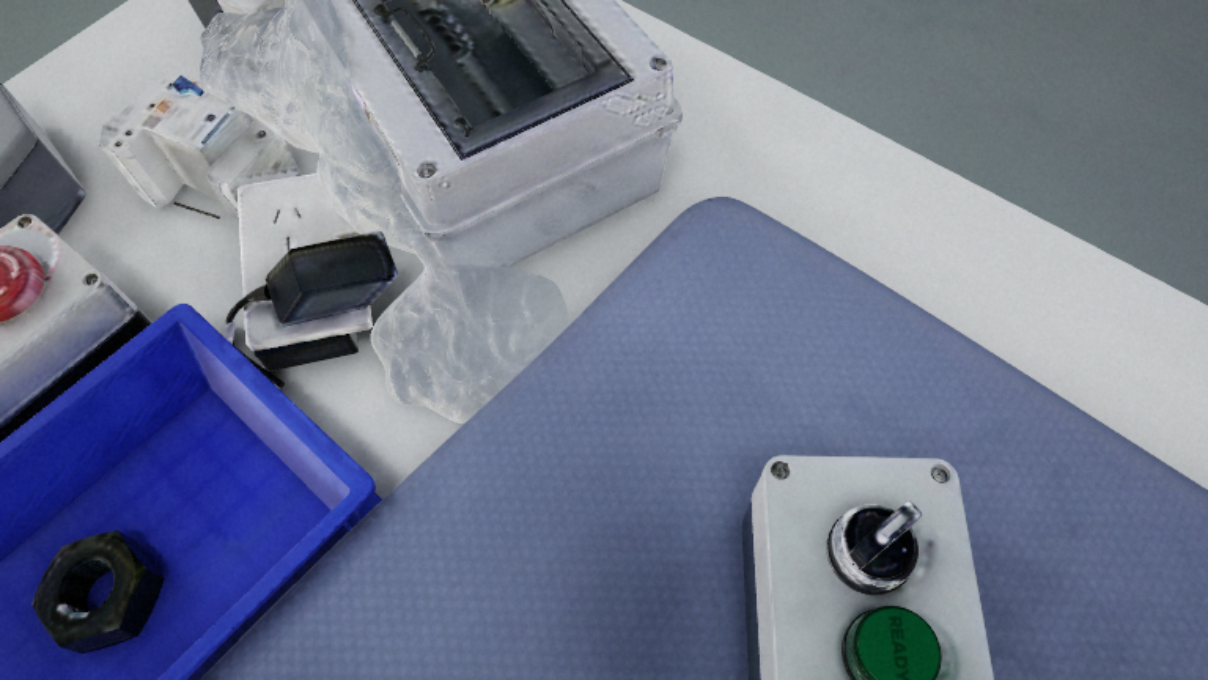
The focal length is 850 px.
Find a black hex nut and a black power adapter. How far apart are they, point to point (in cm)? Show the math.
Black hex nut: pixel (139, 572), depth ≈ 38.6 cm
Black power adapter: pixel (310, 291), depth ≈ 41.1 cm
Offset across the image ≈ 14.7 cm
Depth offset = 41.1 - 38.6 = 2.5 cm
Total distance = sqrt(offset across the image^2 + depth offset^2) = sqrt(14.7^2 + 2.5^2) = 14.9 cm
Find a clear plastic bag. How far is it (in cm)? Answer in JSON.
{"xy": [483, 339], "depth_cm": 43.7}
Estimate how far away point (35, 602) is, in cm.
38.1
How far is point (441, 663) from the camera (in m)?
0.345
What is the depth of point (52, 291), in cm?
40.8
